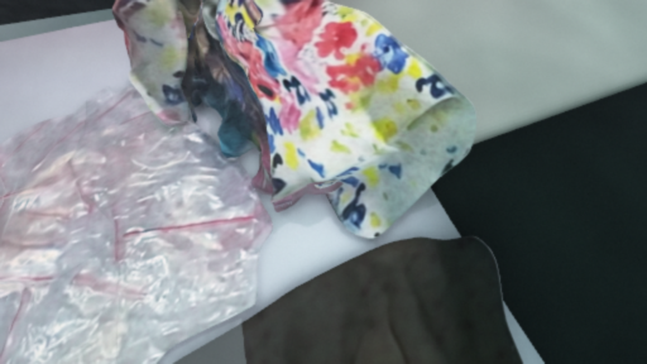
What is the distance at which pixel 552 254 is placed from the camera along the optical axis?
0.29m

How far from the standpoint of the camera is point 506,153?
0.34 m

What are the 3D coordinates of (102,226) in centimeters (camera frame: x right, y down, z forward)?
(-20.8, 4.2, 24.1)

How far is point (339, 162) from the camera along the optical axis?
0.772 ft

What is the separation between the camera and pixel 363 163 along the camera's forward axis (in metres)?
0.25

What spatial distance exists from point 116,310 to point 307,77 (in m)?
0.26

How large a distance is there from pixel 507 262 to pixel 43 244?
1.492 feet

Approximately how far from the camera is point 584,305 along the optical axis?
27.0 centimetres

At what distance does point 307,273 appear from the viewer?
0.25m

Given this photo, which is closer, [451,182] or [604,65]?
[451,182]

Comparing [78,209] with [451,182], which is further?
[451,182]

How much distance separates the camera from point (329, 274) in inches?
9.11

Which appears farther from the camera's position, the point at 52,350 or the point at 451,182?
the point at 451,182

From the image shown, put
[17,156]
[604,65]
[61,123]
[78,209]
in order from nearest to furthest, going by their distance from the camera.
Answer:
[78,209], [17,156], [61,123], [604,65]

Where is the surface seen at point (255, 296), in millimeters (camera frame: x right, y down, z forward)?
(-62, 104, 233)

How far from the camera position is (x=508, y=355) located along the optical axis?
20.8 centimetres

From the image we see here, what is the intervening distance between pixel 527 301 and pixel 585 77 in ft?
1.18

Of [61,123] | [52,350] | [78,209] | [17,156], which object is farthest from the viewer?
[61,123]

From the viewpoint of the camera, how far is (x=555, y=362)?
0.25 metres

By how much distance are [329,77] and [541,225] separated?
0.30 meters

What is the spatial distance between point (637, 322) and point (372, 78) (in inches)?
14.74

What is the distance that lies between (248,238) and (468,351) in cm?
21.3

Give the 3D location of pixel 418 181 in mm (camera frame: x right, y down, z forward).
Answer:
(99, -1, 264)
